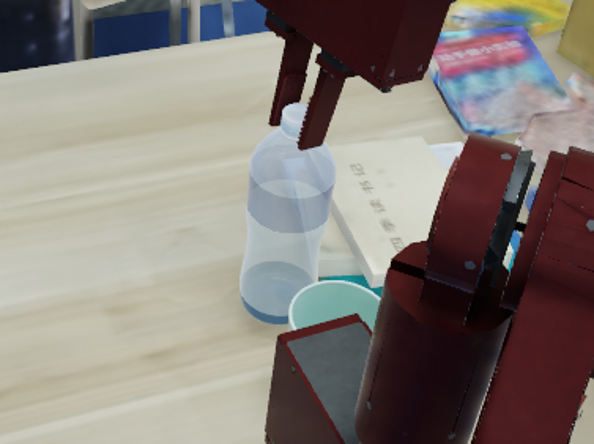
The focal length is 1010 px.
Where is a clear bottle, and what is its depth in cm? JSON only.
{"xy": [301, 205], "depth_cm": 77.3}
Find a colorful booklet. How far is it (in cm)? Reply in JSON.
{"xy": [490, 62], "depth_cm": 119.7}
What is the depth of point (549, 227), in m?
0.300
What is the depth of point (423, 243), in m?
0.373
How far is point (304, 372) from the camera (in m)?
0.459
